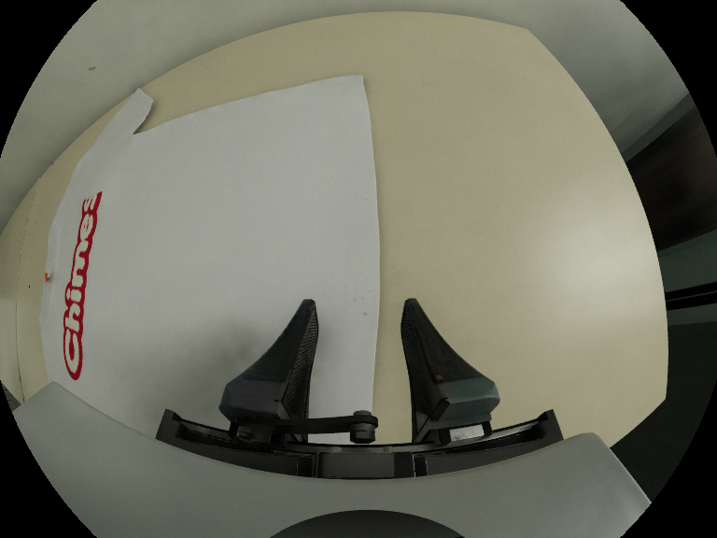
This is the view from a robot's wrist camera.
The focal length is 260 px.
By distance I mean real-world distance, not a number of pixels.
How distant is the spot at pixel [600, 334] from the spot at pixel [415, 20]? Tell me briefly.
About 20.2 inches apart.
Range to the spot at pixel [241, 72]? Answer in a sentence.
Its depth is about 10.5 inches.
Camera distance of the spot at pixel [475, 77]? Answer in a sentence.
The depth is 9.6 inches.
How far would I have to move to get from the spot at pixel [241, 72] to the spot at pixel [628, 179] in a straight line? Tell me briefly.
Roughly 22.7 inches in a straight line.
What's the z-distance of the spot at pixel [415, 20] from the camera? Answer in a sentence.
The camera is 11.0 inches from the spot at pixel [415, 20].
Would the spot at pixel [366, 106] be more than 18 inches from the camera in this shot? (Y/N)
N.
